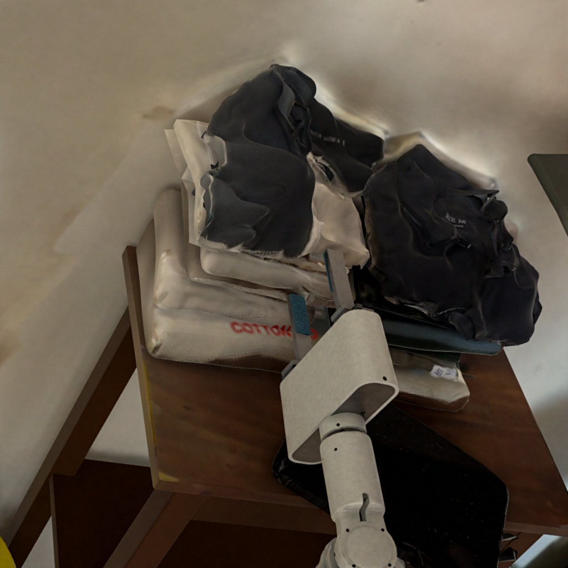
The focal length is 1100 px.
- What's the z-distance of the spot at column 284, row 475 from the camera? [metres]
- 1.23 metres
- What's the z-distance of the grey-brown folded shirt at column 446, row 368 from the camera? [metres]
- 1.46 metres
- What's the z-distance of the black crumpled clothing at column 455, row 229 from the camera? [metres]
- 1.36 metres
- What's the z-distance of the spot at column 376, row 364 from the camera? [metres]
- 1.06 metres
- What's the z-distance of the spot at column 429, row 488 from the camera? [metres]
- 1.32 metres
